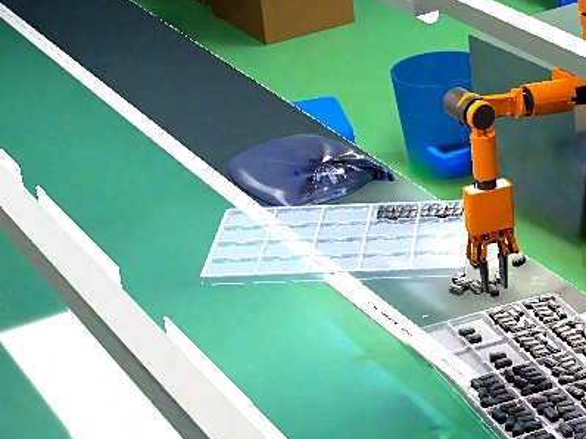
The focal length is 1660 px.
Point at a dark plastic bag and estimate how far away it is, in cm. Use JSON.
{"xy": [267, 167], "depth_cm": 353.7}
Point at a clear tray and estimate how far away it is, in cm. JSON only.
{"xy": [351, 229], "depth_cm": 326.8}
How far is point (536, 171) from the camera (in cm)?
480.9
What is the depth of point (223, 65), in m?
4.231
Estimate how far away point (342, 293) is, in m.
3.051
